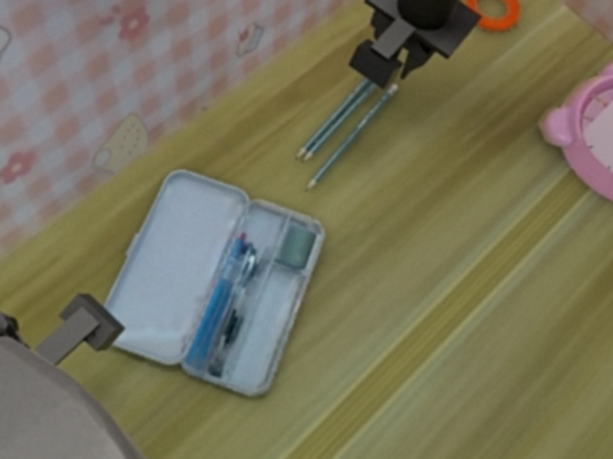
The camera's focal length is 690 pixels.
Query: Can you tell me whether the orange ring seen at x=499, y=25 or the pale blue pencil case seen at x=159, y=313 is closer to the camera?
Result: pale blue pencil case
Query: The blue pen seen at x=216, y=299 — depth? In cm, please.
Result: 70.6
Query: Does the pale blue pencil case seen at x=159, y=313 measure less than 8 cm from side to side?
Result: no
